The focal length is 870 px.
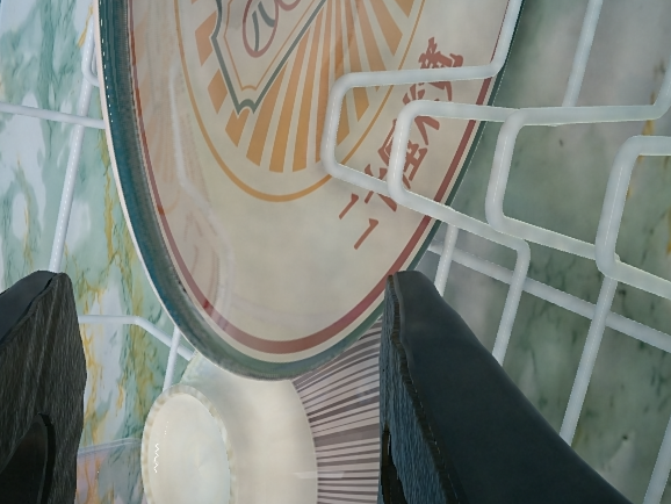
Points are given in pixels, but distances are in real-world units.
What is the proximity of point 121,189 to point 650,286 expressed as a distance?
102 millimetres

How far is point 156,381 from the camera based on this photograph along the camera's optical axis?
16.34 inches

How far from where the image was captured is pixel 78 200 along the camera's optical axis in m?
0.477

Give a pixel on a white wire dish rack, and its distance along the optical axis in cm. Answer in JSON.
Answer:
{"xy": [608, 232], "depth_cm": 14.9}

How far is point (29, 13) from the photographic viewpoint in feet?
1.737

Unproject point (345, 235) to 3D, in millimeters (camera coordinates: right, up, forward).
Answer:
(2, 4, 218)

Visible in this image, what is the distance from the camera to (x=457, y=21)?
0.251 metres

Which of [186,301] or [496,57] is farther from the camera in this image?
[496,57]

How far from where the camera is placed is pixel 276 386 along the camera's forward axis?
0.770 feet

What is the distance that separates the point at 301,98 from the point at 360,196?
43 mm

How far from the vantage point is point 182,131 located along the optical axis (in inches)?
5.61

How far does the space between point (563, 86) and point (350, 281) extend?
0.093 metres

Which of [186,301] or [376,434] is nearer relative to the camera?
[186,301]

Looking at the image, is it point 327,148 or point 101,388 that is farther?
point 101,388

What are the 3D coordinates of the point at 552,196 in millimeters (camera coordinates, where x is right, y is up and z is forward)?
(64, 16, 259)

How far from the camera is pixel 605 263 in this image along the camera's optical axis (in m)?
0.151

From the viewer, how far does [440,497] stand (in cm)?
4.8

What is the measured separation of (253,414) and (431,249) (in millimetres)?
71
